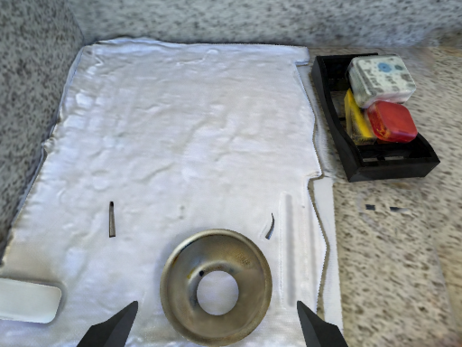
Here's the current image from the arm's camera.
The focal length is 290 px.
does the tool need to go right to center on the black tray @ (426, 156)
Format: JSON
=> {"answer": true}
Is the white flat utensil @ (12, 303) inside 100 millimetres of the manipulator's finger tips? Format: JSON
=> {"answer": false}
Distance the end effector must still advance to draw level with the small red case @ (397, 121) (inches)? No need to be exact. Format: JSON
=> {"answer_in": 6}
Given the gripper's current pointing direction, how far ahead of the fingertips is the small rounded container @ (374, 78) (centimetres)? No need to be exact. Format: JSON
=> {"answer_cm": 17}
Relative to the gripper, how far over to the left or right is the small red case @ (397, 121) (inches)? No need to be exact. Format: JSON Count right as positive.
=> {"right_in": 7}
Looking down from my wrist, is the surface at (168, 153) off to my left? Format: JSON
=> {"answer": true}
